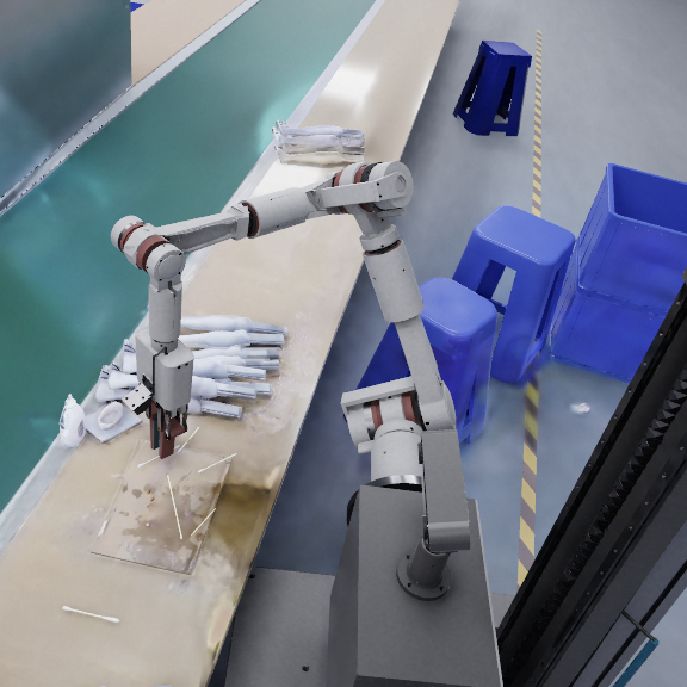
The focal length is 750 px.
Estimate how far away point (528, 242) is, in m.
2.40
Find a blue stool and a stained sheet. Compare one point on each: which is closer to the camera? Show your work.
Blue stool: at (489, 249), depth ≈ 238.6 cm
Stained sheet: at (153, 521), depth ≈ 102.7 cm
Depths: 102.7 < 238.6
Closer to the camera: stained sheet
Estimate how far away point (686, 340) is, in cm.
75.6
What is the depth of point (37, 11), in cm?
153.7
